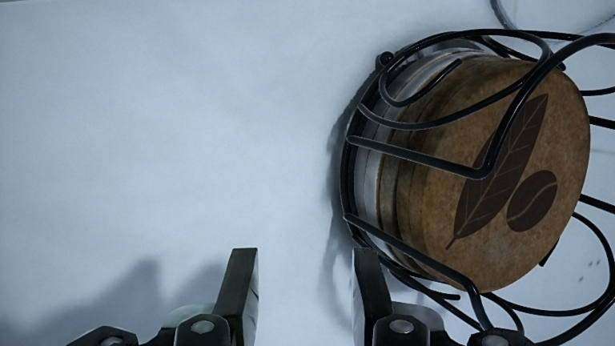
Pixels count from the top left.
Q: in the gripper frame, how should the end effector translate to align with the black wire coaster holder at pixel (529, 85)? Measure in mm. Answer in a sentence.

In the wrist camera view, aligning the jaws with the black wire coaster holder takes a move of 70 mm right and 50 mm up.

How far must I translate sideways so my jaws align with the coaster at pixel (373, 203)? Measure in mm. Answer in a sentence.

Taken left-right from the claw, the coaster at pixel (373, 203) is located 27 mm right.

wrist cam: the cable at pixel (509, 22) above or below the jaws' center line, how far
Measure in mm. Answer in a sentence.

From the hand camera's perspective, the cable at pixel (509, 22) is offset from the gripper centerline by 59 mm up.

Is the cork coaster at pixel (446, 95) less than 50 mm away from the gripper tips or not?

no

how much to move the arm left or right and up or down so it lines up with the spot at pixel (548, 121)
Measure in mm. Answer in a sentence.

To face the spot at pixel (548, 121) head-on, the hand should translate 99 mm right and 25 mm up.

